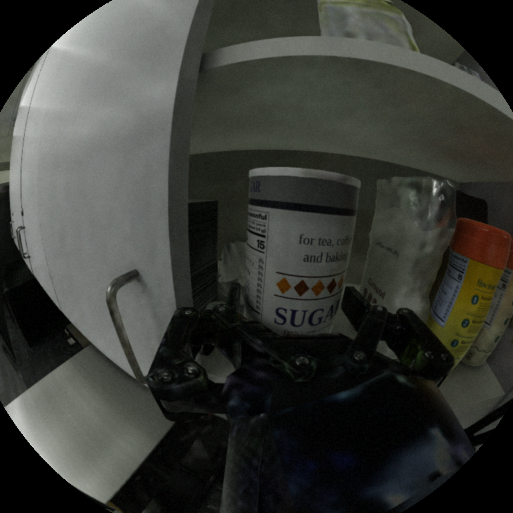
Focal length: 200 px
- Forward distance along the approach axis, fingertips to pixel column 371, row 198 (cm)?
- 20 centimetres.
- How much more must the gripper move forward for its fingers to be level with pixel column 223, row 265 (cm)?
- 19 centimetres.
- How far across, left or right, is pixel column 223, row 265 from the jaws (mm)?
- Left 93 millimetres.
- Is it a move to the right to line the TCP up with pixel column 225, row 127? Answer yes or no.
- No.
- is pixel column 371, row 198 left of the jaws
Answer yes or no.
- No.
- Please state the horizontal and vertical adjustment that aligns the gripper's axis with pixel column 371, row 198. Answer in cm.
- Right 18 centimetres; up 9 centimetres.
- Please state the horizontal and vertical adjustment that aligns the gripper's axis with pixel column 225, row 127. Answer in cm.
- Left 7 centimetres; up 18 centimetres.
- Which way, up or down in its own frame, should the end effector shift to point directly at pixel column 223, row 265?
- Down.
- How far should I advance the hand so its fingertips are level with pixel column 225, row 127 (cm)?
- 12 centimetres.
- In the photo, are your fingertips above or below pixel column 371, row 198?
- Below.
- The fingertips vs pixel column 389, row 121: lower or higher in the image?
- Lower.
